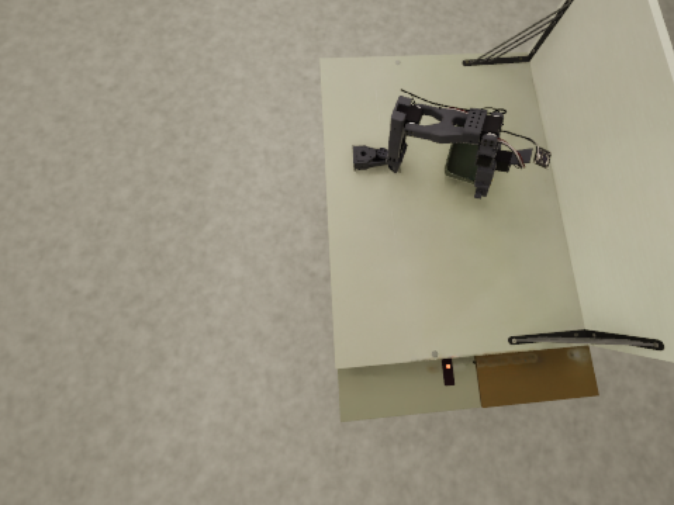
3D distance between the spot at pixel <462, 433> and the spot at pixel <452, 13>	2.23 m
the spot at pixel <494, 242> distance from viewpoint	0.66 m
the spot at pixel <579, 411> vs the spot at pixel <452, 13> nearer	the spot at pixel <579, 411>
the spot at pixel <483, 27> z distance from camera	1.56 m
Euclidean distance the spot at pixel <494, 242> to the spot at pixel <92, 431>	1.75 m
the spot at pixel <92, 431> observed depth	1.41 m
